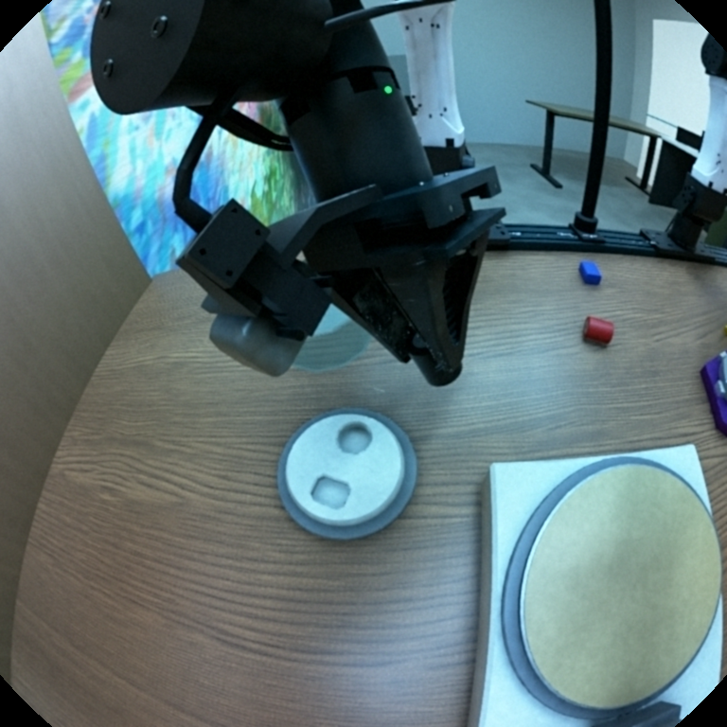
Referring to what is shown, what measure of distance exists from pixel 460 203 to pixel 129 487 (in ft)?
1.273

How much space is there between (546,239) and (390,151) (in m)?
0.434

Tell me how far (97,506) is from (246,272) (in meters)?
0.373

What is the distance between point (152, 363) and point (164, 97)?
1.411 ft

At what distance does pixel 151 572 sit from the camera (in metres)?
0.218

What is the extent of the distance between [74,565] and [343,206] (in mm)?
435

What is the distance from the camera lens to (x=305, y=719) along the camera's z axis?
0.135 m

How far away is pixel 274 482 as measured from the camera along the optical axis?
27.0cm

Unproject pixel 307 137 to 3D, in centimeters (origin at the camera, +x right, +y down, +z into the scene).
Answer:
(-2.3, -9.2, 11.2)

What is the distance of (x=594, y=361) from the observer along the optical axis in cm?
29.8

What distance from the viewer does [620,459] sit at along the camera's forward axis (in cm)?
18.2

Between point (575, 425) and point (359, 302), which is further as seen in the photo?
point (575, 425)

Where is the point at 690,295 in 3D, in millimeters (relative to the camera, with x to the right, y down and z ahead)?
(526, -109, 336)

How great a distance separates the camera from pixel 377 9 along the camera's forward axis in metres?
0.066

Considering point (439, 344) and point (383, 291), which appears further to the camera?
point (383, 291)

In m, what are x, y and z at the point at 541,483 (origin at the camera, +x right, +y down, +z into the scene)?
(0.122, 0.082, 0.193)

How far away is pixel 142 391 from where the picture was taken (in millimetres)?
367

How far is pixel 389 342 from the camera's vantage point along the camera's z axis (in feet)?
0.612

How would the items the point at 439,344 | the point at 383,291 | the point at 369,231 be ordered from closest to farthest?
the point at 369,231 < the point at 439,344 < the point at 383,291

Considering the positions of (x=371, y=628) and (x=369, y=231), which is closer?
(x=369, y=231)

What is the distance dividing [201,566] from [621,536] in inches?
12.63

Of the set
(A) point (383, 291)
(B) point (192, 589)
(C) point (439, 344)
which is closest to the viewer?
(C) point (439, 344)

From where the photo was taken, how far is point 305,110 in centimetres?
11.5
